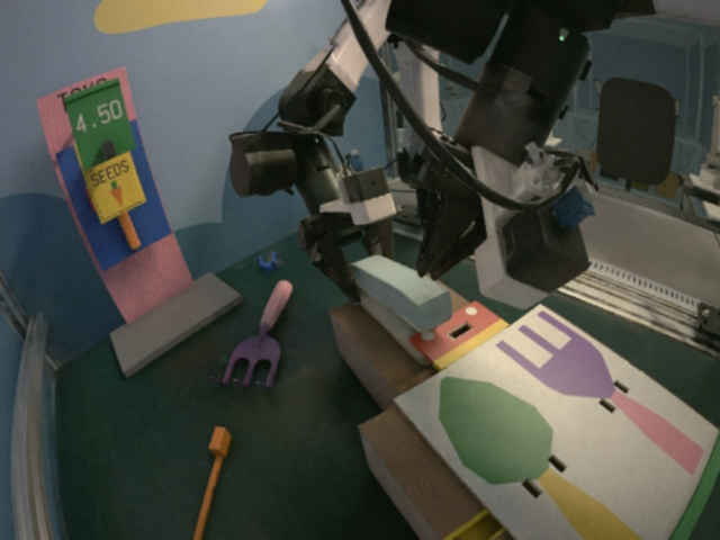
Depth-wise, the orange stick at (218,434) or the toy fork at (260,345): which comes first?

orange stick

Compare the depth of the rectangular board at (631,457) and the point at (203,167); which is closer to the camera?

rectangular board at (631,457)

What distance is there between the grey stapler at (416,302) and the orange stick at (218,434), in cm? Digits only.

24.2

Estimate how far from the lens the grey stapler at (416,302) is. Answer in cm. Digits only.

26.3

